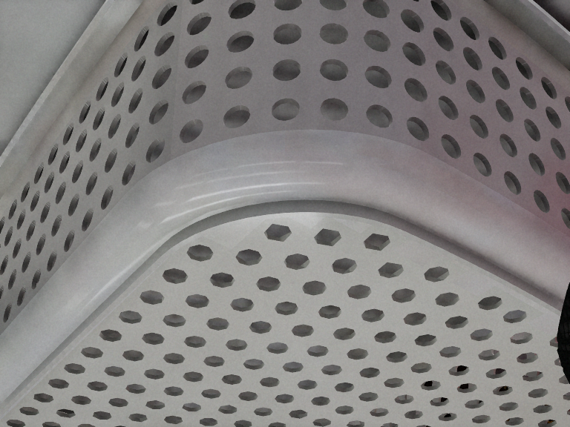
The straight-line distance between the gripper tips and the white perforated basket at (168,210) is 74 mm.
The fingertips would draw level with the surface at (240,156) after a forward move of 63 mm.
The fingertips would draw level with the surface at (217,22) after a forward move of 104 mm.
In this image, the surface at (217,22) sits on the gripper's left.
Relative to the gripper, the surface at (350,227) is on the right.
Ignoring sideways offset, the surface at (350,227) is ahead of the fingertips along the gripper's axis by 64 mm.
